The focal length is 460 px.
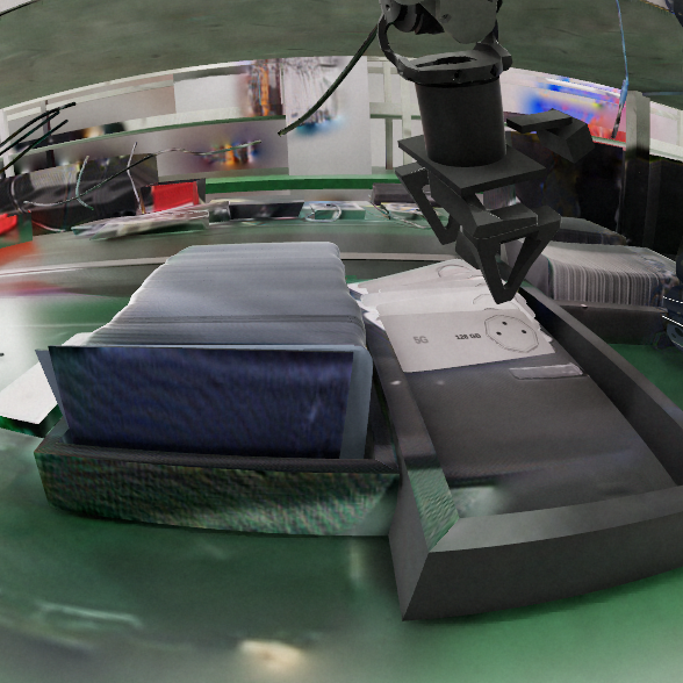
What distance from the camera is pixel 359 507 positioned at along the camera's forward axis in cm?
24.1

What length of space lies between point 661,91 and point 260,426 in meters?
1.249

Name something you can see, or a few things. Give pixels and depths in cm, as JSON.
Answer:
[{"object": "dark grey tray", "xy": [519, 522], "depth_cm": 19.6}]

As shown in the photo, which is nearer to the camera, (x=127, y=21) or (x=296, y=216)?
(x=127, y=21)

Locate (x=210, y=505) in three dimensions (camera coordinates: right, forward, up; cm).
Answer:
(-7.0, 23.9, -9.2)

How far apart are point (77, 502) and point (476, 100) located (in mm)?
347

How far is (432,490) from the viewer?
216 millimetres

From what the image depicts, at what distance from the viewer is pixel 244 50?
83.8cm

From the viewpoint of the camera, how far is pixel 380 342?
0.372m

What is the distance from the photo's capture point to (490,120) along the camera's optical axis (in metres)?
0.263

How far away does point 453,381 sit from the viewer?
35.2 cm

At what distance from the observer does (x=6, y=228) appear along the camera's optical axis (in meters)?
1.077

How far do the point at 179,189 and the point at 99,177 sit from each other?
25.4 centimetres

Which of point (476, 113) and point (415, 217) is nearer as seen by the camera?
point (476, 113)

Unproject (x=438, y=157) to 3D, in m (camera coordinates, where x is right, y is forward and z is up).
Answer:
(0.068, 0.290, 0.121)

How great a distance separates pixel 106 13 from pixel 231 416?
58.7 centimetres

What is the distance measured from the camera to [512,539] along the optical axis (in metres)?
0.186

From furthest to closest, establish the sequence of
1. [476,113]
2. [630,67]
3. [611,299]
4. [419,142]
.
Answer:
[630,67]
[611,299]
[419,142]
[476,113]
